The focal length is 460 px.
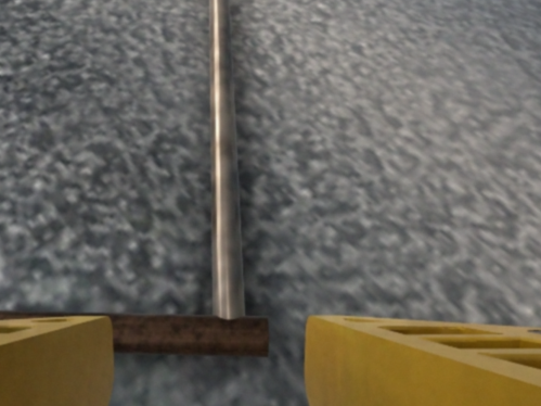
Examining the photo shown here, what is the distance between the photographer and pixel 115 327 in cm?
11.4

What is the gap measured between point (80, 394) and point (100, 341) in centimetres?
1.1

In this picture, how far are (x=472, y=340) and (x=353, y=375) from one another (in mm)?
15

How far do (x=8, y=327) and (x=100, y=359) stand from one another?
19 mm

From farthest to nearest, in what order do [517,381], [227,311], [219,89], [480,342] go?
[219,89], [227,311], [480,342], [517,381]

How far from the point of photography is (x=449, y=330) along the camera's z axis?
0.065 metres

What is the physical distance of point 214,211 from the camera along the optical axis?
0.138m

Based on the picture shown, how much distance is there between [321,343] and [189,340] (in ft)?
0.167

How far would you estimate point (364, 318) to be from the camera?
76 millimetres

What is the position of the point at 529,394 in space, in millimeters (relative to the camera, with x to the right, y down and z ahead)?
(16, 12, 30)

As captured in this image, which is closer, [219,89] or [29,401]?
[29,401]

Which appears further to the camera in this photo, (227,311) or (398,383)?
(227,311)

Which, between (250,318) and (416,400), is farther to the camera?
(250,318)

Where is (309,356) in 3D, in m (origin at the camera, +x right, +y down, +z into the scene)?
(0.007, 0.027, 0.082)

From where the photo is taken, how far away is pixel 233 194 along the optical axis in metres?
0.141

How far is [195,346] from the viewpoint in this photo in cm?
11.5

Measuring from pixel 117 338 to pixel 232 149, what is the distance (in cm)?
7.0

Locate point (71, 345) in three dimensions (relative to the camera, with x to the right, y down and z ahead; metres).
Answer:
(-0.027, 0.020, 0.059)

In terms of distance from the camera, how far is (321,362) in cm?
7.5

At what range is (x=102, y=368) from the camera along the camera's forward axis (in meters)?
0.075

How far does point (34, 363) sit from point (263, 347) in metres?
0.076

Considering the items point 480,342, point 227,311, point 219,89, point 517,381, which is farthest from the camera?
point 219,89

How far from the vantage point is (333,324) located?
0.225ft
